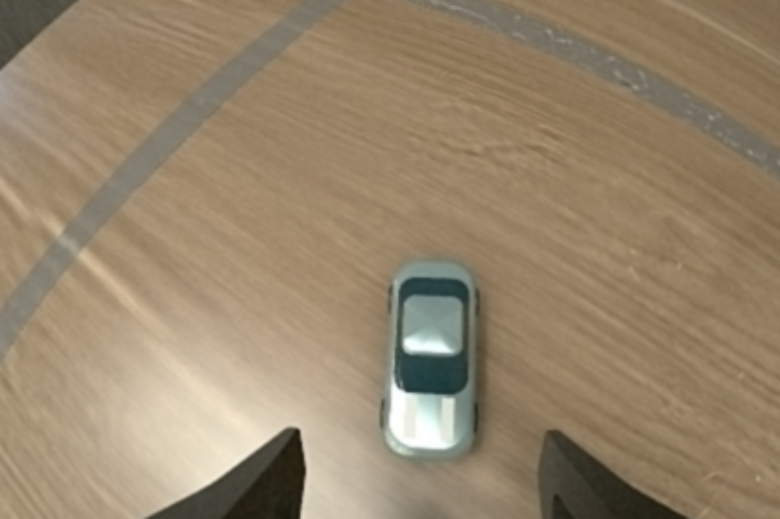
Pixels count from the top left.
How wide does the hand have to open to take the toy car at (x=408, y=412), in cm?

3.0 cm

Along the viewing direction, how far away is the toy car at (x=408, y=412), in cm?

16.5 cm

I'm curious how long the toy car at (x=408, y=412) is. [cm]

7.1 cm

